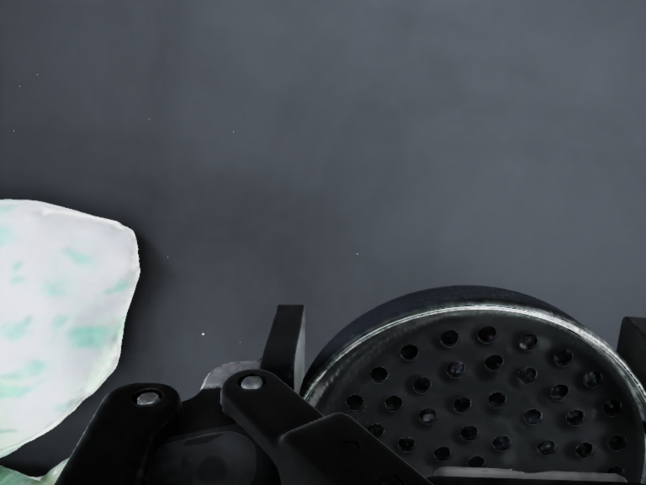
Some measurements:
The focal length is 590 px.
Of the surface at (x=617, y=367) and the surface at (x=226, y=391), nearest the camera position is the surface at (x=226, y=391).
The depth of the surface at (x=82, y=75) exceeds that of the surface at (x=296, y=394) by 11 centimetres.
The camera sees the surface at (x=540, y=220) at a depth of 23 centimetres.
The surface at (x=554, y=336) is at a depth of 13 centimetres.
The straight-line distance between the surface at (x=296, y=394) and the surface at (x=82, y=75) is 17 centimetres.
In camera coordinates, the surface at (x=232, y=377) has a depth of 11 centimetres.
